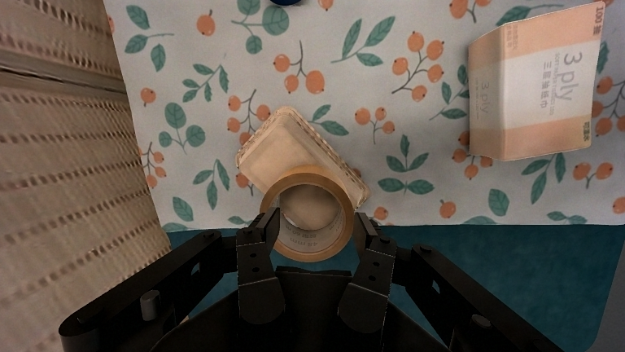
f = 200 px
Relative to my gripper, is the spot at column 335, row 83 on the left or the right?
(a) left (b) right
(b) right

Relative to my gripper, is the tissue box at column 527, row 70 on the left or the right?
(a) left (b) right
(b) right

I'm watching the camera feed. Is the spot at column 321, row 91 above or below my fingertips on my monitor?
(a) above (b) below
(a) above

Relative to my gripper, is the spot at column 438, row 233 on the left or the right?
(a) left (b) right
(b) right

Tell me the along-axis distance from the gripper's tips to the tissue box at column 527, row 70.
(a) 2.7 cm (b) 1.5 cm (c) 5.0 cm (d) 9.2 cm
(d) 9.2 cm

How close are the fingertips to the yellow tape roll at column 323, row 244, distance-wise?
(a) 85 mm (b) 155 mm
(a) 85 mm

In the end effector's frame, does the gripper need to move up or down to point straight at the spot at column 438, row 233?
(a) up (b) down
(b) down

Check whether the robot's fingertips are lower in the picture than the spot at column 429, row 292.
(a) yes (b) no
(b) no

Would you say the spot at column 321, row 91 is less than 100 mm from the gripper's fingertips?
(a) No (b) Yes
(a) No

